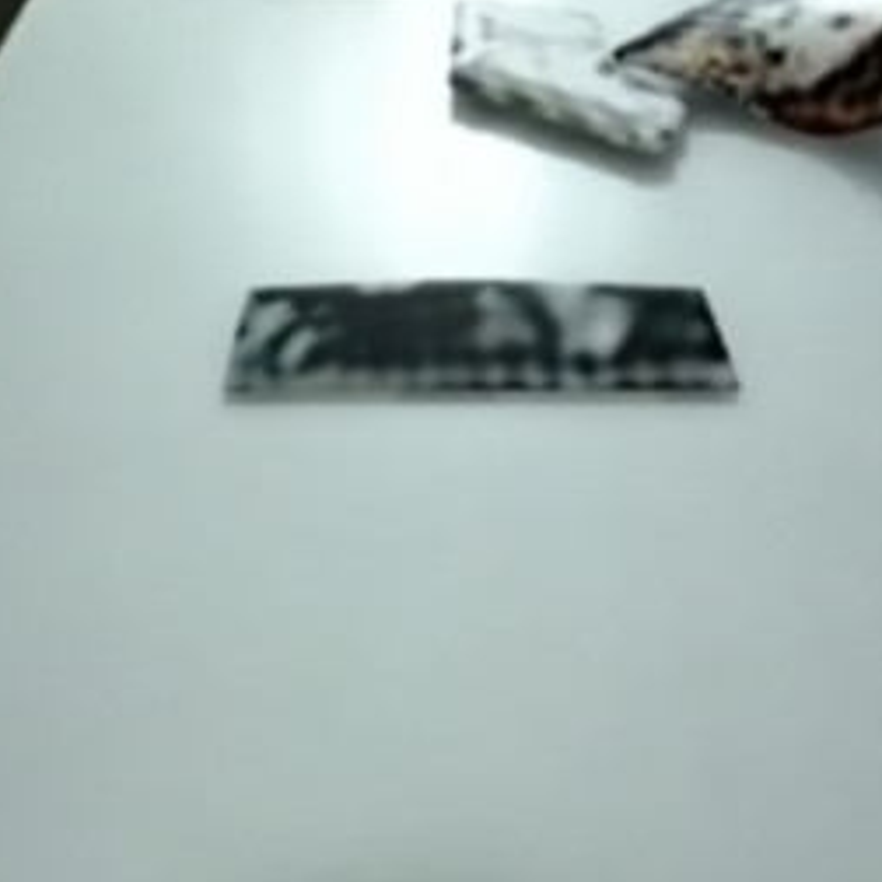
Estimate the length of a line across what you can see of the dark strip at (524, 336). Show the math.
Actual size ≈ 11.0 cm
Edge pixels: (234, 336), (721, 336)
Apparent size = 721 - 234 = 487 px
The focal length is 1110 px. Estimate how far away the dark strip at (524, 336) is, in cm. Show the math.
Distance from the camera = focal length * actual size / apparent size = 1110 * 11.0 / 487 = 25.1 cm
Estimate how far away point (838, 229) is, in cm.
27.9
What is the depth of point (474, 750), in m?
0.179
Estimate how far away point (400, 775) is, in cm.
17.6
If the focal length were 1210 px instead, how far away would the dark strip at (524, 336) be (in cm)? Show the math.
Distance from the camera = focal length * actual size / apparent size = 1210 * 11.0 / 487 = 27.3 cm
